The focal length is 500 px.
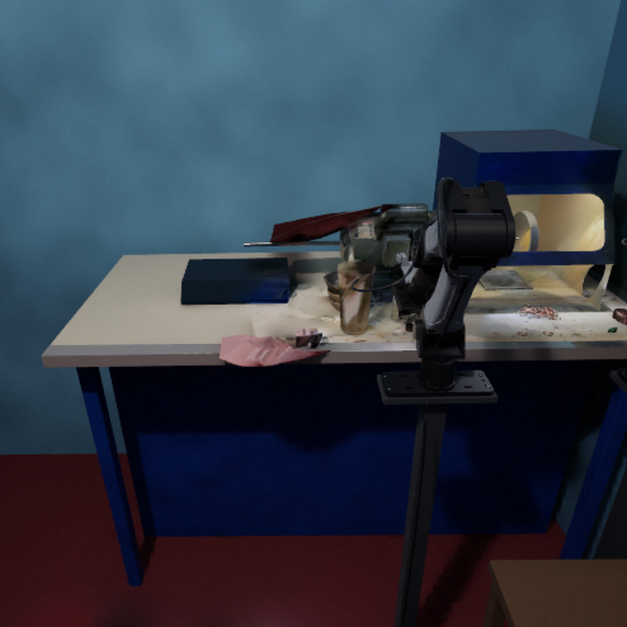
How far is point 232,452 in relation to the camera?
158.5cm

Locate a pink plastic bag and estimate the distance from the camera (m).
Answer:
(235, 352), 1.086 m

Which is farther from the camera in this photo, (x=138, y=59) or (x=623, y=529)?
(x=138, y=59)

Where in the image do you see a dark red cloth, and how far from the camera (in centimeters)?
[300, 231], 132.2 centimeters

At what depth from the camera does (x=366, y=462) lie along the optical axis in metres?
1.623

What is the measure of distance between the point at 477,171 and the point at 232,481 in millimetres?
1177

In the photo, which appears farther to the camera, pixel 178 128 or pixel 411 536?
pixel 178 128

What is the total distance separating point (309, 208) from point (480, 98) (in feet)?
1.989

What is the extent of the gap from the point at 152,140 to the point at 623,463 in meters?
1.663

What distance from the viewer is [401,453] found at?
1611 millimetres

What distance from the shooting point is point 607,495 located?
1556 millimetres

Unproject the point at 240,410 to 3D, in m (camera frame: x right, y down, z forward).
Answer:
(-0.220, 0.288, 1.509)

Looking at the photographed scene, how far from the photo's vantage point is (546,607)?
0.971 meters

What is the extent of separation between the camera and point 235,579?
63.97 inches

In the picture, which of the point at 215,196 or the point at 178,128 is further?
the point at 215,196

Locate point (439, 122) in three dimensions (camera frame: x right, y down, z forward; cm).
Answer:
(38.1, -58.2, 153.9)

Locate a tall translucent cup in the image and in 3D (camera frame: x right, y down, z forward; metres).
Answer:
(356, 302), at (0.093, -0.026, 1.135)

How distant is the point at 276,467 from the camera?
162.0cm

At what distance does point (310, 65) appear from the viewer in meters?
1.446

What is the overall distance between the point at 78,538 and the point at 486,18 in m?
2.096

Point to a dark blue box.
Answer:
(245, 274)
